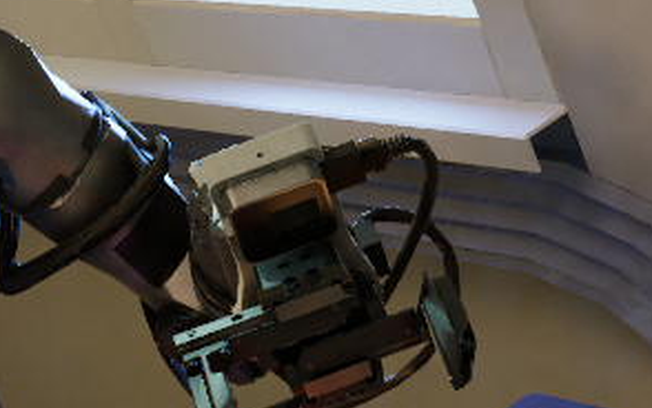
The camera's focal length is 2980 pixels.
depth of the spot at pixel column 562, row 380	1.9 m
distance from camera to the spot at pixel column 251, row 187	1.2 m
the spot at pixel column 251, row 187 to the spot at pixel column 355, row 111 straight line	0.6 m
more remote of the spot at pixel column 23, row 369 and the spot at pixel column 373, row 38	the spot at pixel column 23, row 369
